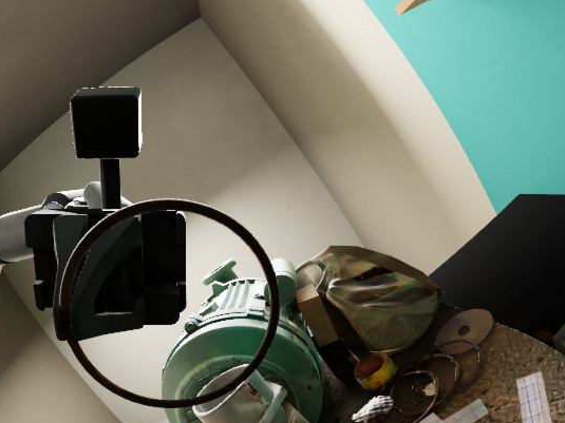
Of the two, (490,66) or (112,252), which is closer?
(112,252)

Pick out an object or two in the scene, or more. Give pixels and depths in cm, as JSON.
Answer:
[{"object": "yellow tape roll", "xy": [368, 367], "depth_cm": 49.9}, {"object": "cutting disc", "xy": [484, 321], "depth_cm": 43.4}, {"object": "blue lined strip", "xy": [532, 407], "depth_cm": 27.0}, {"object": "small cardboard box", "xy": [305, 296], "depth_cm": 49.4}, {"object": "ring", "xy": [203, 210], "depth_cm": 14.5}]

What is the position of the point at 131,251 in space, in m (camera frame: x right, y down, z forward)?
(-0.085, 0.022, 0.202)

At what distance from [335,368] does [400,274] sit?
18.2cm

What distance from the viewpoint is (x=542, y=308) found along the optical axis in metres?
0.621

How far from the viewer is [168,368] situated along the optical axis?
0.387 meters

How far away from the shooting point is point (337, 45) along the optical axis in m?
1.589

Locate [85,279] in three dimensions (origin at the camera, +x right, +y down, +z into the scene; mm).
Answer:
(-84, 28, 146)

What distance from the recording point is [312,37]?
173.8 centimetres

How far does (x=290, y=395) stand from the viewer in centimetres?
37.4

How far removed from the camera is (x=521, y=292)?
0.709 metres

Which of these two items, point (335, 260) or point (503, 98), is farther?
point (503, 98)

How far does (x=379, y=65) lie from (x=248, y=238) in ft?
4.747

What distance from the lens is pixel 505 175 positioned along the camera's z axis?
1124 millimetres

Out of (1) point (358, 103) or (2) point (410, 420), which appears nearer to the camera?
(2) point (410, 420)

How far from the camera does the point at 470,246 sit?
3.423 ft

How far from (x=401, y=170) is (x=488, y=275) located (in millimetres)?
1062

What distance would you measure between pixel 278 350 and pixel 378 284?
242 mm
